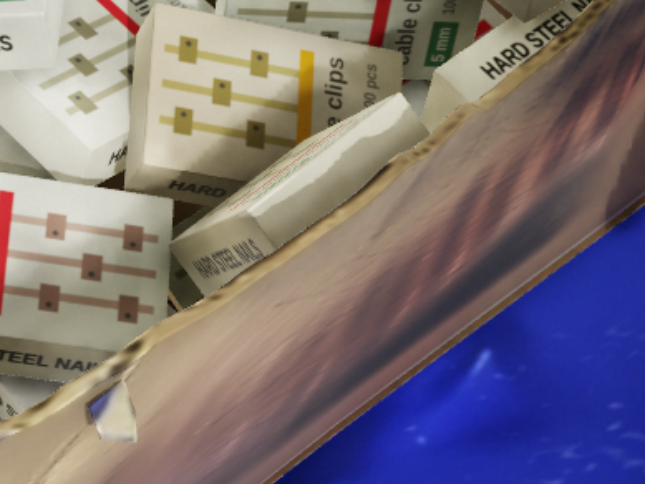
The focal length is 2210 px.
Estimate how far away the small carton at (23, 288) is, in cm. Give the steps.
True size ~ 6.6 cm
Endpoints: (11, 374), (39, 179)
Apparent size = sqrt((39 - 11)**2 + (374 - 179)**2) = 197 px
Distance from the camera = focal length * true size / apparent size = 2210 * 6.6 / 197 = 74.0 cm
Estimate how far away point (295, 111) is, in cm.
76.5
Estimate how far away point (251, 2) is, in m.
0.778
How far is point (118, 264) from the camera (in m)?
0.725
